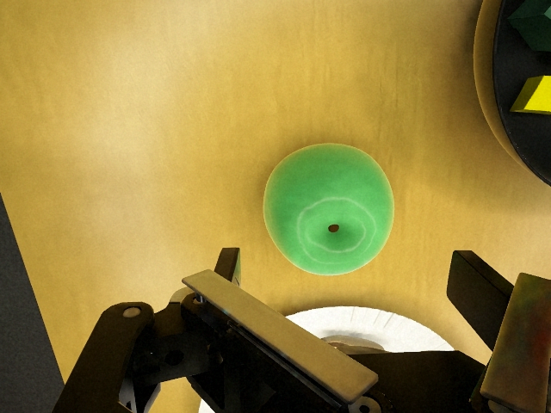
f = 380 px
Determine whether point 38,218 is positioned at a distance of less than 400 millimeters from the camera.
Yes
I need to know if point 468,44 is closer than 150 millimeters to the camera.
No
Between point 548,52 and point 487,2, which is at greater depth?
Point 548,52
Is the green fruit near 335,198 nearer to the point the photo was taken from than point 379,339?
Yes
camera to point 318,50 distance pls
~240 millimeters
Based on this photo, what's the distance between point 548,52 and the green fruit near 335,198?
~170 millimeters
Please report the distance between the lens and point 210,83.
~246 millimeters
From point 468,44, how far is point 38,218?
~312 millimeters
